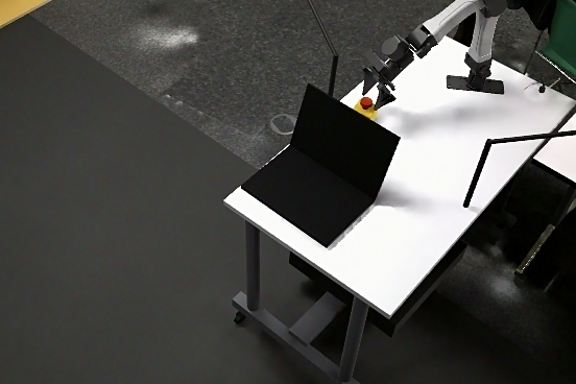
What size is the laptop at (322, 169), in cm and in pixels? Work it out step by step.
Real span: about 38.3 cm
Edge pixels: (289, 222), (360, 113)
Apparent span = sqrt((360 - 289)^2 + (222 - 113)^2) = 130 px
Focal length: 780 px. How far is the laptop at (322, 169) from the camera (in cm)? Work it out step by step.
Distance from the camera = focal length * real span / apparent span = 780 * 38.3 / 130 = 229.8 cm
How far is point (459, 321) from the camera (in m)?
2.99
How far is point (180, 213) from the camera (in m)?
3.30
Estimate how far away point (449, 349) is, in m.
2.91
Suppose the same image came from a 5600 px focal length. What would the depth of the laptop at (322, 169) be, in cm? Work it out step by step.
Distance from the camera = focal length * real span / apparent span = 5600 * 38.3 / 130 = 1649.8 cm
